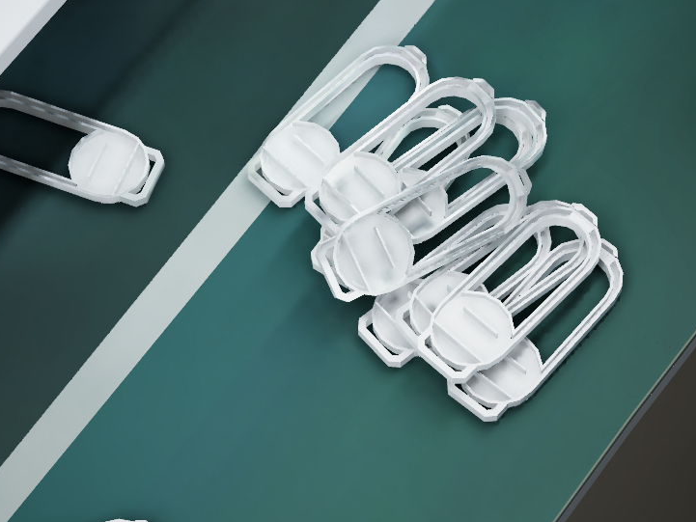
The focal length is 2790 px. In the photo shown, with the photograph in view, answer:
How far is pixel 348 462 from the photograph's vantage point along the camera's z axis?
2.083 metres

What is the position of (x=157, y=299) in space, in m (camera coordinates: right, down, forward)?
(-0.147, 0.030, 2.151)

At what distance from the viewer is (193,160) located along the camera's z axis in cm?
221.1

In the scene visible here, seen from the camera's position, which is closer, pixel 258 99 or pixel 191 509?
pixel 191 509

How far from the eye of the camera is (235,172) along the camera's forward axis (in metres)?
2.205

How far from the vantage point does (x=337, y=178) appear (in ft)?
7.020

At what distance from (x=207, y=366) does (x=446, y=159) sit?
0.242 metres

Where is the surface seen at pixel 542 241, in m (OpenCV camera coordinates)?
(0.151, -0.015, 2.163)

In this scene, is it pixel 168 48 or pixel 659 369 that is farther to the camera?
pixel 168 48

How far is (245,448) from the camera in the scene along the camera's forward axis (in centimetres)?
209.1

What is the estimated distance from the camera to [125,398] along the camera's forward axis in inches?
83.15

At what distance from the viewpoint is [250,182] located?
7.205ft

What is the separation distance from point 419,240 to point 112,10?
34.6cm

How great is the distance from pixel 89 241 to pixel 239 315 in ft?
0.451

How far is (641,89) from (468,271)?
8.44 inches

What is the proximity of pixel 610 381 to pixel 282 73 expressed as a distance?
375mm

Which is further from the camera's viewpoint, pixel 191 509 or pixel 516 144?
pixel 516 144

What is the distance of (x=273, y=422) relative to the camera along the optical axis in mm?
2100

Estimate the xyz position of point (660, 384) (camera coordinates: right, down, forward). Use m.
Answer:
(0.237, 0.094, 2.117)

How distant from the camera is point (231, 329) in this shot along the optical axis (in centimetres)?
213.6

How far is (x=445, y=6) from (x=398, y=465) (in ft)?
1.332
